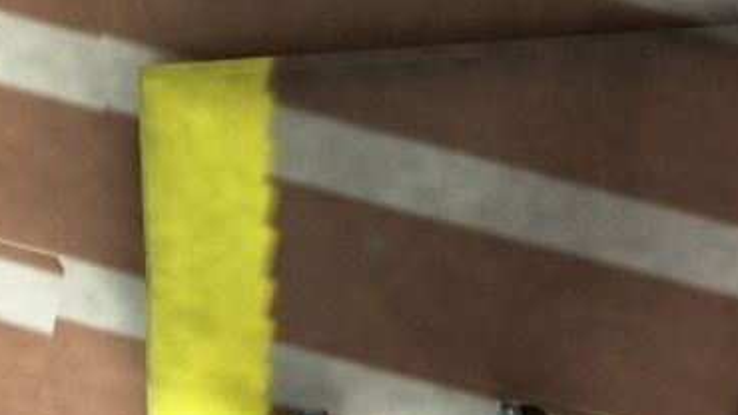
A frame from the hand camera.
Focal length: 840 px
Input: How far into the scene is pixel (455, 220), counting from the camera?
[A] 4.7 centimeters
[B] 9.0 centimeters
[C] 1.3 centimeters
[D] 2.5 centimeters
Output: [B] 9.0 centimeters
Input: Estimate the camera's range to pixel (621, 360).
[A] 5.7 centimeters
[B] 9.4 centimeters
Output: [B] 9.4 centimeters
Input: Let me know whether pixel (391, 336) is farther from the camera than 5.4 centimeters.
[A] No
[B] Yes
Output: [B] Yes
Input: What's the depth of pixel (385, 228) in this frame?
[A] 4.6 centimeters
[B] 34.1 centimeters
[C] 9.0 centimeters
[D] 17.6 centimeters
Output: [C] 9.0 centimeters
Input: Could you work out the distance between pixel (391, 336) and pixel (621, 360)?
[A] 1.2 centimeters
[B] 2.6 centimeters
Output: [B] 2.6 centimeters
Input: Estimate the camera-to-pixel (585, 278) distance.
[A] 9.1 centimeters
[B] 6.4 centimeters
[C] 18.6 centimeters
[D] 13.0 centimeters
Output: [A] 9.1 centimeters
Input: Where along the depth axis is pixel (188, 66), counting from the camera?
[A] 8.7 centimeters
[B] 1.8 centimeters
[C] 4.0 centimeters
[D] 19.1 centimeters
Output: [A] 8.7 centimeters
